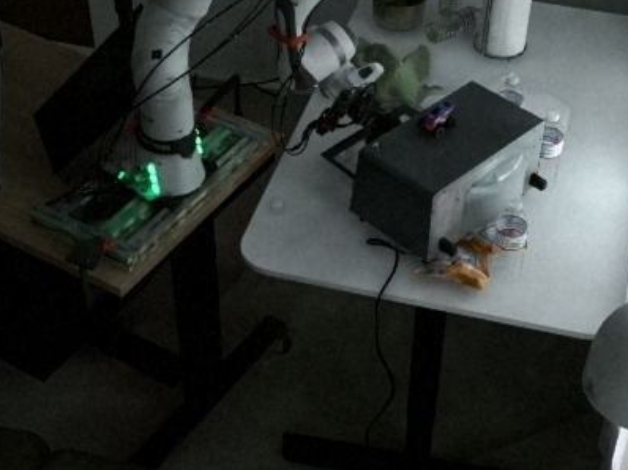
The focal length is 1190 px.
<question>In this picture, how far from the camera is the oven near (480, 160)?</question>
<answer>approximately 2.39 meters</answer>
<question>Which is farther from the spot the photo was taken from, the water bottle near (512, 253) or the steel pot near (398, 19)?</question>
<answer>the steel pot</answer>
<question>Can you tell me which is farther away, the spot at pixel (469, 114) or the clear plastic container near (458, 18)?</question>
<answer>the clear plastic container near (458, 18)</answer>
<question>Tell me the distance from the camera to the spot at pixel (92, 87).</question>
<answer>approximately 2.70 meters</answer>
